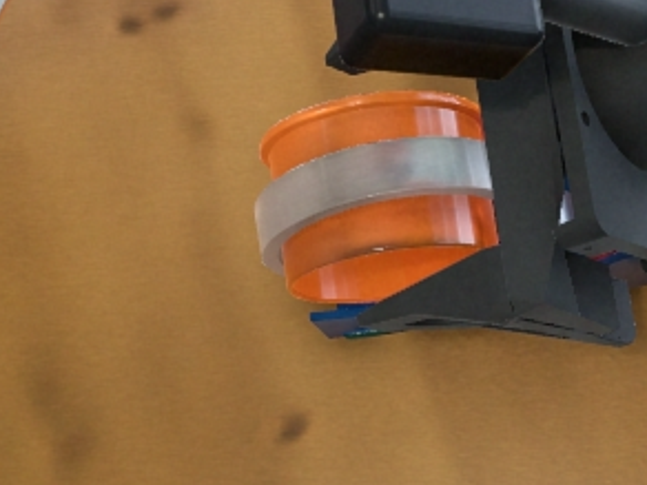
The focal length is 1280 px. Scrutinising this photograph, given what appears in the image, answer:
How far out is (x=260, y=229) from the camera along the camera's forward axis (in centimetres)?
42.8

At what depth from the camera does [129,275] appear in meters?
0.518

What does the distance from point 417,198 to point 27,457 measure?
199mm

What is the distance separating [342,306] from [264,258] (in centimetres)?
6.6

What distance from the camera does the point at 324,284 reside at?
462mm

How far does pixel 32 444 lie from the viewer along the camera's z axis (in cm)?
50.6

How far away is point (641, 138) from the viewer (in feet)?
1.062

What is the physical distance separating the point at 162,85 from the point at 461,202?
0.571ft

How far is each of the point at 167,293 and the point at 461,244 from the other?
0.149m

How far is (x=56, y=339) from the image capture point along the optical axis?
51.6 cm

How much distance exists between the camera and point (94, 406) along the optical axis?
505 millimetres

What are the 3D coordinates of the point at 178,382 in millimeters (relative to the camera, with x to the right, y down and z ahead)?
(-56, 54, 501)

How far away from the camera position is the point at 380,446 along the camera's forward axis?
0.478 meters

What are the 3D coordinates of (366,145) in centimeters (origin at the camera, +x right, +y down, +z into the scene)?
(1.4, -3.0, 39.9)

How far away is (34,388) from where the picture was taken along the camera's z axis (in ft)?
1.680

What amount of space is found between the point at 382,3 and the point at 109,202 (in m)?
0.285

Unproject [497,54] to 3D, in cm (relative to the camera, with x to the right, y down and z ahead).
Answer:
(3.8, -4.1, 27.8)
